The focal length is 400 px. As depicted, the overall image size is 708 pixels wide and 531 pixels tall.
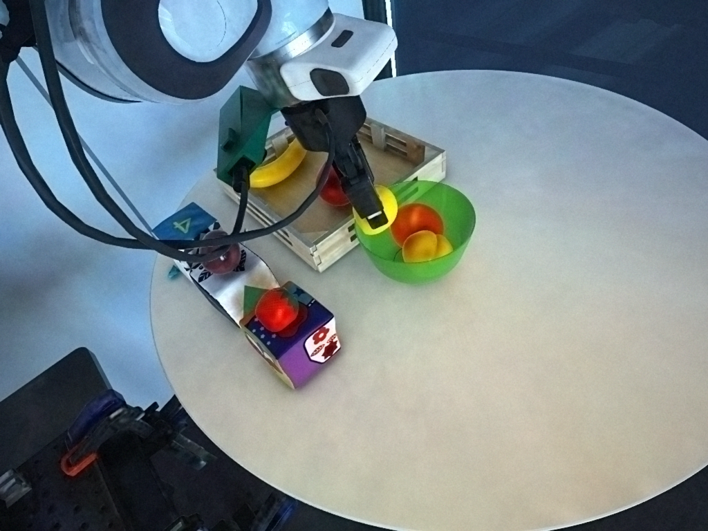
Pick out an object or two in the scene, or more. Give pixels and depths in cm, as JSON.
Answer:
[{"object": "red fruit", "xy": [274, 309], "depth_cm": 41.9}]

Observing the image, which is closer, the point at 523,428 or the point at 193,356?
the point at 523,428

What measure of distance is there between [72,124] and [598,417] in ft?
1.583

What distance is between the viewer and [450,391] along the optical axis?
0.446 meters

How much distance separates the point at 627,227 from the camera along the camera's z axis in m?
0.554

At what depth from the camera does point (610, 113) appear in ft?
2.389

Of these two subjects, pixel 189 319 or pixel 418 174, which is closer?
pixel 189 319

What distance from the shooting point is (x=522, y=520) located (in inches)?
14.17

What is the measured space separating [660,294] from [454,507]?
35.2 centimetres

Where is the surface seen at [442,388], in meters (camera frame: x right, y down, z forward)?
(0.100, 0.139, 0.449)

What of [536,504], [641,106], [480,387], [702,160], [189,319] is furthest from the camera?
[641,106]

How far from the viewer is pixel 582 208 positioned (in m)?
0.590

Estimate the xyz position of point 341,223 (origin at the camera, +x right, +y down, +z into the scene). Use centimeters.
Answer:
(-1.8, -6.0, 57.5)

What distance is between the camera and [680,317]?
459 millimetres

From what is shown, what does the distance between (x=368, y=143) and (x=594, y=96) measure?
44.6 cm

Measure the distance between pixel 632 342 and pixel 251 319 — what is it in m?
0.431

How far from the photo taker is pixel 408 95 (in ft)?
2.923

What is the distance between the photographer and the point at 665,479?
0.362 metres
